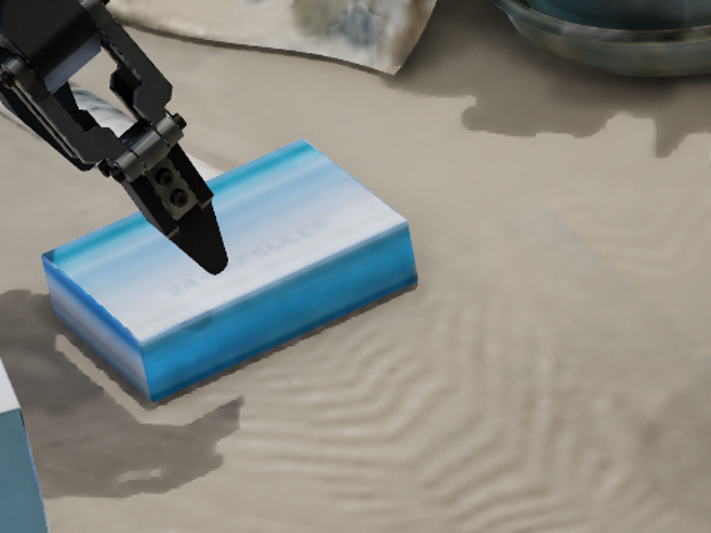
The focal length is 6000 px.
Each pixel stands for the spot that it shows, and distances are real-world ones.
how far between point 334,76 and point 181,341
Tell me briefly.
Straight line: 0.6 ft.
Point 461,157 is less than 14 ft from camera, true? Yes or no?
yes
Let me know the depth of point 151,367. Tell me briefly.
6.4 ft, roughly.
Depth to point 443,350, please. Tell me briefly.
I'd estimate 6.4 ft.
